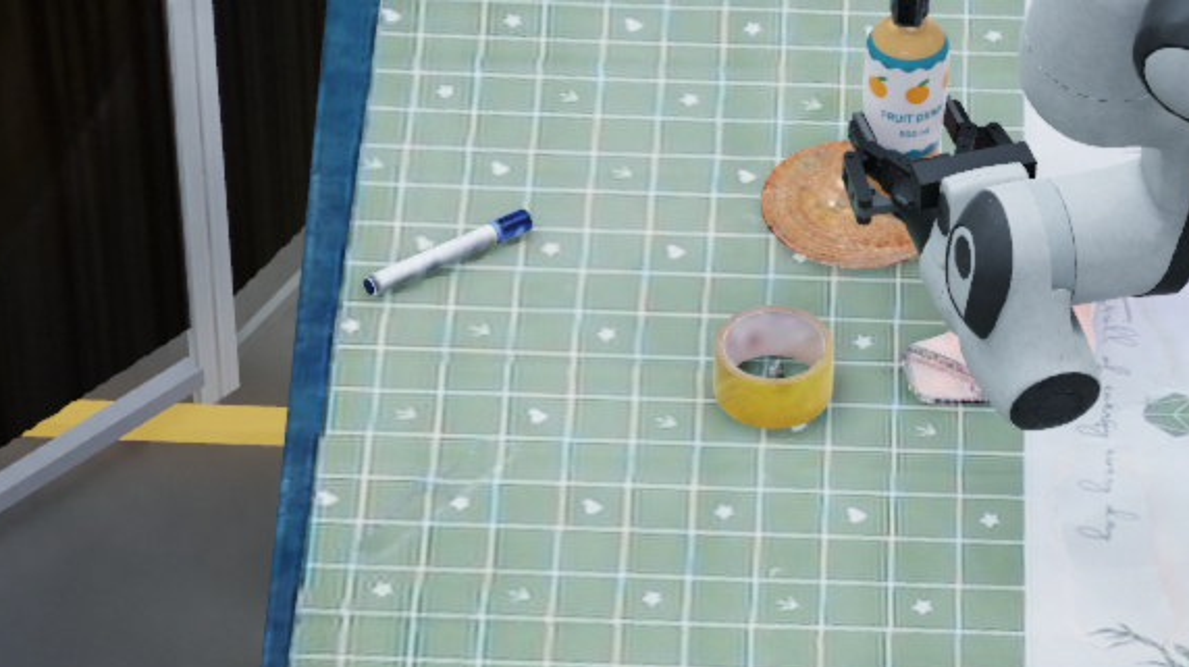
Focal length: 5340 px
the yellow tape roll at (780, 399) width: 0.09 m.
